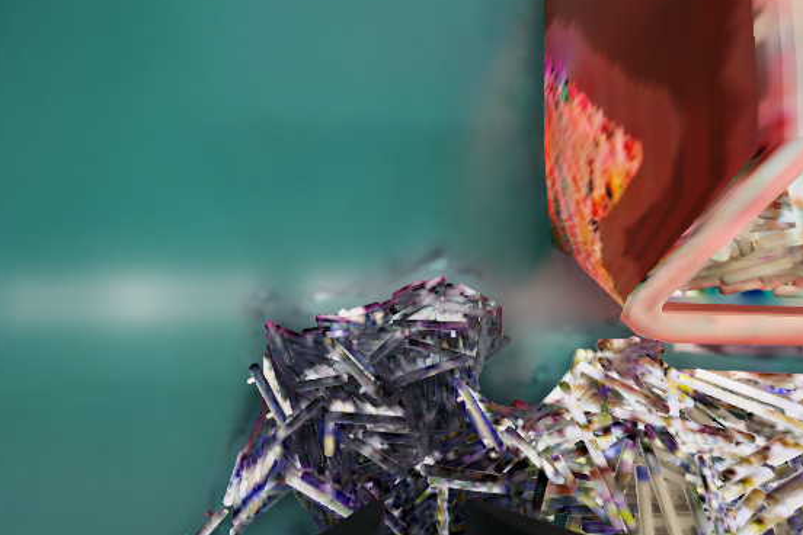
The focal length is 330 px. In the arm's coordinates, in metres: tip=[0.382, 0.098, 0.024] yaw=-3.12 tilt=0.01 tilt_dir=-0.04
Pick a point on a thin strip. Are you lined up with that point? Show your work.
Thin strip: pixel (444, 512)
Spot straight below the gripper: (419, 497)
Error right in the picture: about 0.006 m
Error up in the picture: about -0.001 m
Picture right, in the arm's axes = (cos(yaw), sin(yaw)) = (cos(-3.12), sin(-3.12)) = (-1.000, -0.022)
Picture up, in the arm's axes = (-sin(yaw), cos(yaw)) = (0.022, -1.000)
Move = error right * picture right + error up * picture up = 0.006 * (-1.000, -0.022) + (-0.001) * (0.022, -1.000) = (-0.006, 0.001) m
Goal = tip + move = (0.382, 0.098) + (-0.006, 0.001) = (0.376, 0.099) m
Distance to move = sqrt((-0.006)^2 + 0.001^2) = 0.006 m
Lined up (within 0.02 m)? 0.006 < 0.02, so yes
